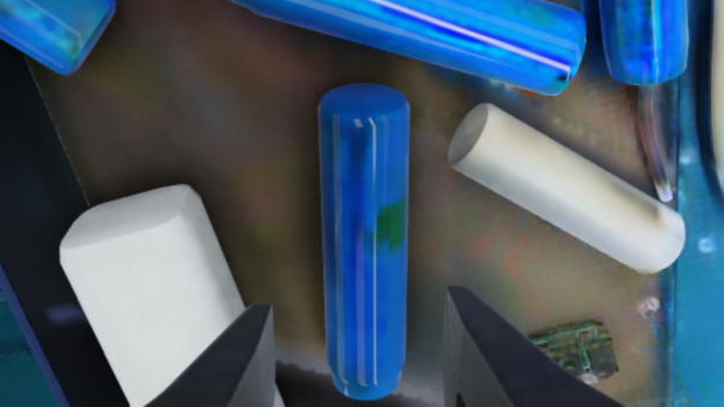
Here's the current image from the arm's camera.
### Nearest to the fingers out of the spot at pixel (159,174) and the blue battery at (359,327)?
The blue battery at (359,327).

### need to line up on the spot at pixel (81,159), how much each way
Use m.
Left by 0.047 m; up by 0.010 m.

### Estimate the sideways and vertical offset of the spot at pixel (482,58) from the gripper's line of sight. Use m.
Right by 0.018 m; up by 0.033 m.

### How far does the hand need to go straight ahead to be even with the spot at pixel (482,58)? Use m.
0.020 m.

### How far does the hand have to reach forward to get level with the spot at pixel (81,159)? Use m.
0.034 m.

